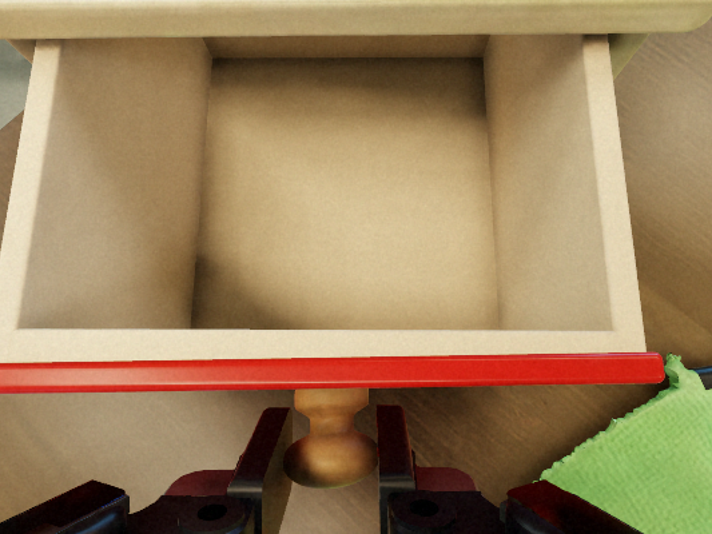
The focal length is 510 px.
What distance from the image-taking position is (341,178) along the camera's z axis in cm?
18.4

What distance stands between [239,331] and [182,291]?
8.5 centimetres

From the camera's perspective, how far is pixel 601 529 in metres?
0.074

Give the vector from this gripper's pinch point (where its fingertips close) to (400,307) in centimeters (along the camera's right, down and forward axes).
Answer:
(2.0, -3.2, 4.0)

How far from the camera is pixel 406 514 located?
0.086 metres

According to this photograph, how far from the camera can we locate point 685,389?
166 mm

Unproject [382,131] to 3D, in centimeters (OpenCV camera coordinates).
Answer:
(1.0, -5.0, 18.8)

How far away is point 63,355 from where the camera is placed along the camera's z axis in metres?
0.088

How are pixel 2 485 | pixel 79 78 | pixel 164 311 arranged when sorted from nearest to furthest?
pixel 79 78, pixel 164 311, pixel 2 485

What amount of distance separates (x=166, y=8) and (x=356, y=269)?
103mm

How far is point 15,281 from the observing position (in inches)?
3.59

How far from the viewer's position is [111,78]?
12.2 centimetres

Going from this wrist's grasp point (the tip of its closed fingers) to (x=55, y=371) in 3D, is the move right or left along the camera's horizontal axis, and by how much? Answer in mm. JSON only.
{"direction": "left", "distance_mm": 44}

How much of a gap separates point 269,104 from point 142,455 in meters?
0.132

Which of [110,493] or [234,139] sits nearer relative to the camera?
[110,493]

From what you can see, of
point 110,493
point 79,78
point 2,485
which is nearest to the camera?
point 110,493

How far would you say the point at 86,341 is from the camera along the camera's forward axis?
0.089 m

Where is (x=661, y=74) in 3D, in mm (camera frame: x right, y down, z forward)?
(125, -79, 208)

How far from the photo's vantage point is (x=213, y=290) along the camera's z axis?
0.175m

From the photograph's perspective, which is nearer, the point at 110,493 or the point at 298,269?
the point at 110,493

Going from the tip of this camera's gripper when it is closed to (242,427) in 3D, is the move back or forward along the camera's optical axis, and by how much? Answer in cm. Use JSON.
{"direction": "forward", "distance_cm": 4.5}

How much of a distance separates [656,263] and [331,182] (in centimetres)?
12.3

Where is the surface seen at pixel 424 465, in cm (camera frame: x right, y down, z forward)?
(2.3, 6.7, 17.2)

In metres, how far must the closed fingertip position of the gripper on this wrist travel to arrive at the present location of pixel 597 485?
0.091

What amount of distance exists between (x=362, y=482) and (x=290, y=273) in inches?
2.92

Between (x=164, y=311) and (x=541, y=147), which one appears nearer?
(x=541, y=147)

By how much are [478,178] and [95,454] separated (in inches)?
6.42
